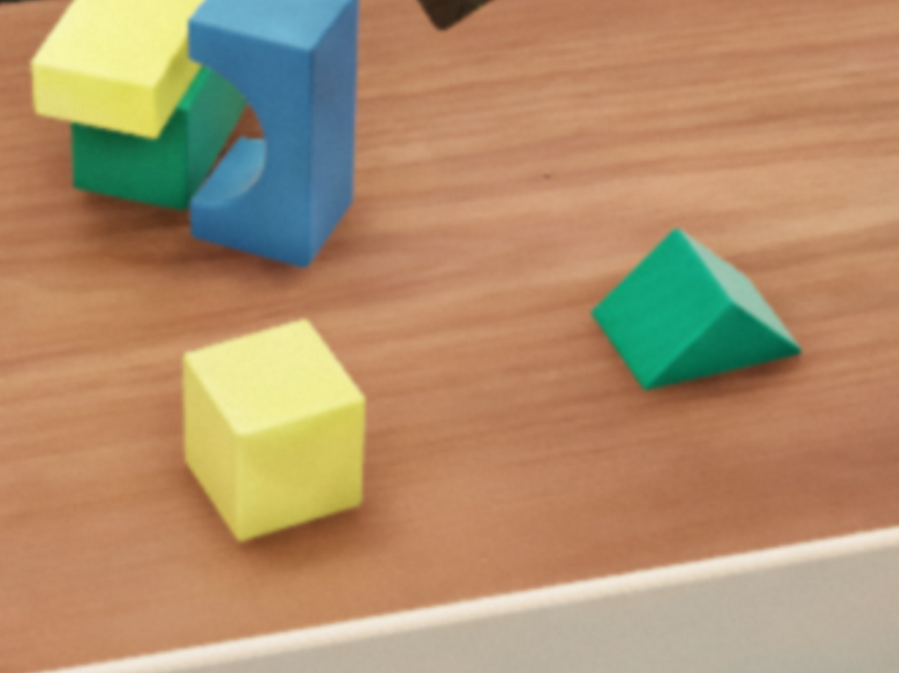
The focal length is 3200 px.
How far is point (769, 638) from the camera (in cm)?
44.9
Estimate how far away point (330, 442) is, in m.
0.65
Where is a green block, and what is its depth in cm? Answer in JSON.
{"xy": [652, 314], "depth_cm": 71.0}
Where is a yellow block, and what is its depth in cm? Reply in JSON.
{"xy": [301, 464], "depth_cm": 65.4}
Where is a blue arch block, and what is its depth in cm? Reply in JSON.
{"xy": [287, 42], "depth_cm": 69.2}
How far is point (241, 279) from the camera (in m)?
0.73
